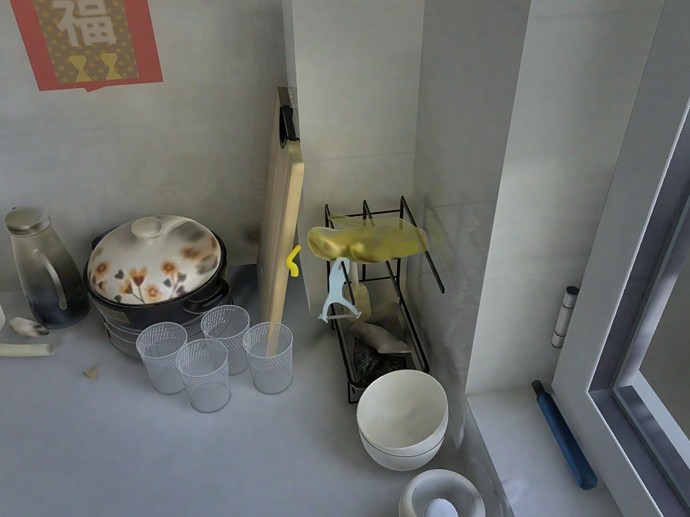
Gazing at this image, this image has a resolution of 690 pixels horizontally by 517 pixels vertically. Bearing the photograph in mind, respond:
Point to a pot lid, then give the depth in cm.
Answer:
[176, 242], 103.7 cm

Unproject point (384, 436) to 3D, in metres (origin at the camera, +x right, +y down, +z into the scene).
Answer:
(0.057, 0.257, 0.899)

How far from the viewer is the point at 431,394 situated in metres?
0.903

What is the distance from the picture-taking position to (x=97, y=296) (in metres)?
1.006

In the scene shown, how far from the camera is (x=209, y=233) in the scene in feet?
3.575

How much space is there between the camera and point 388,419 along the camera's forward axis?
0.918 meters

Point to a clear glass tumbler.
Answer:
(153,351)

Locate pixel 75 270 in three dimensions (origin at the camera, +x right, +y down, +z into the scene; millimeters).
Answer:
(-479, 21, 1111)

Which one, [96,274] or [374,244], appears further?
[96,274]

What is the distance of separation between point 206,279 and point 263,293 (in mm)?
119

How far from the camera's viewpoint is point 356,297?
102.5 cm

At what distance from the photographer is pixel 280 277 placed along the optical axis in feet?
3.112

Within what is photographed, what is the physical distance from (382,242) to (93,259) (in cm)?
49.9

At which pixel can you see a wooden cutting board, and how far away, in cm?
(274, 290), 96.4 cm

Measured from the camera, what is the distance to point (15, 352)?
1.071 m

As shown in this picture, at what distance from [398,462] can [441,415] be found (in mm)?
93

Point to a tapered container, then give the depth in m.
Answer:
[67,297], 1.099 m

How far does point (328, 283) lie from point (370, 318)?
0.096m

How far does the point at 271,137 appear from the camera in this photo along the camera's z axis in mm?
1086

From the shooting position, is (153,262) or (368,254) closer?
(368,254)

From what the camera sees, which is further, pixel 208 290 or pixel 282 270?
pixel 208 290
